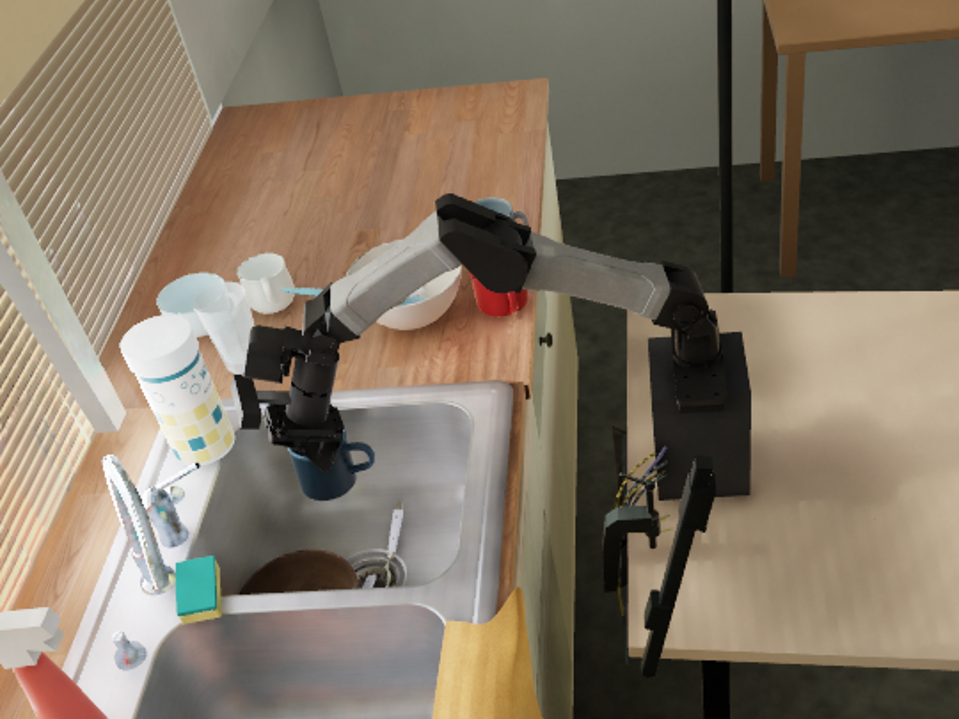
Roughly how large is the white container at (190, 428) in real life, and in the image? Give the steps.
Physical size ≈ 22.9 cm
Opposite edges: (147, 319), (216, 459)
Size in the image = √((216 - 147)² + (459 - 319)²) = 156 px
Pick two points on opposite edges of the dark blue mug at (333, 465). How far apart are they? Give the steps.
Physical size ≈ 12.0 cm
Opposite edges: (298, 477), (374, 453)
Size in the image = √((374 - 298)² + (477 - 453)²) = 80 px
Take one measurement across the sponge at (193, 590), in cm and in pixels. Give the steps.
Physical size ≈ 5.8 cm
Opposite edges: (176, 591), (219, 589)
Size in the image = √((219 - 176)² + (591 - 589)²) = 43 px
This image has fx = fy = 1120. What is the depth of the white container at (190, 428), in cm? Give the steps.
Distance = focal length × physical size / size in the image = 1120 × 22.9 / 156 = 164.4 cm
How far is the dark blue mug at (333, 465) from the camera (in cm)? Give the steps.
Distance = focal length × physical size / size in the image = 1120 × 12.0 / 80 = 168.0 cm
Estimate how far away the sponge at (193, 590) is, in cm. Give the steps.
Distance = focal length × physical size / size in the image = 1120 × 5.8 / 43 = 151.1 cm
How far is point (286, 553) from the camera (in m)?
1.78
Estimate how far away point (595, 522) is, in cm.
273.9
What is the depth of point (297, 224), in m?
2.15
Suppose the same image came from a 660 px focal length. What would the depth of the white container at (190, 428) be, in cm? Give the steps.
Distance = focal length × physical size / size in the image = 660 × 22.9 / 156 = 96.9 cm
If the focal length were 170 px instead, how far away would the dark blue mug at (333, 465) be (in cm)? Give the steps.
Distance = focal length × physical size / size in the image = 170 × 12.0 / 80 = 25.5 cm
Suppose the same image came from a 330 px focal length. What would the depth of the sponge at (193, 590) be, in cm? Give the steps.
Distance = focal length × physical size / size in the image = 330 × 5.8 / 43 = 44.5 cm
